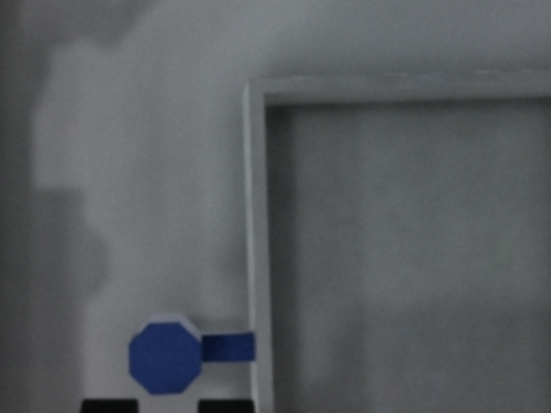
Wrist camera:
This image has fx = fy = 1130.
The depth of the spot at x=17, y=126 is 254 mm.
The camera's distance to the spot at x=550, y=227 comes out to 254 mm.
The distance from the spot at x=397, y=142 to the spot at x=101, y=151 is 67 mm.
